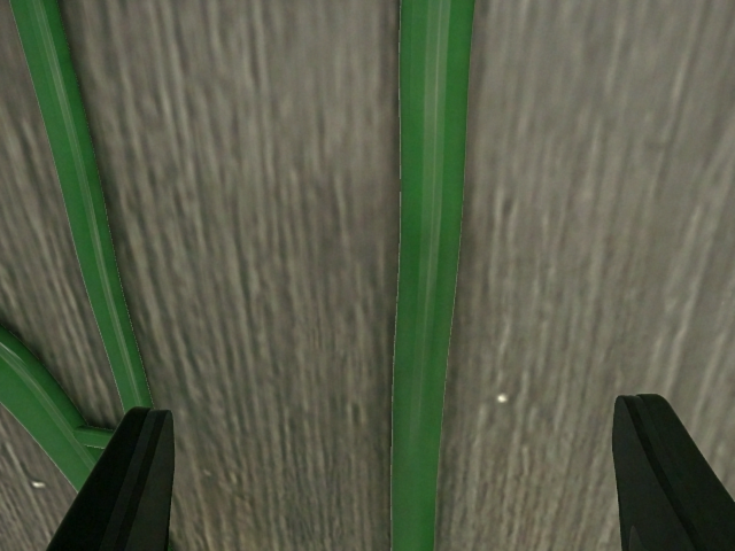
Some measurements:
Determine how far the end effector tips are from the green hanger near column 439, row 156. Measure in metres. 0.052 meters
How far off is the spot at column 38, row 62 from whoever took this picture? Measure in metres. 0.119 meters
The spot at column 679, row 33: nearer than 0.2 meters to the end effector's fingertips? yes
How far are the pincers' tips from the spot at column 308, row 297? Measure in metres. 0.051 meters
Is the spot at column 38, row 62 on the left or right of the gripper as seen in the photo? left
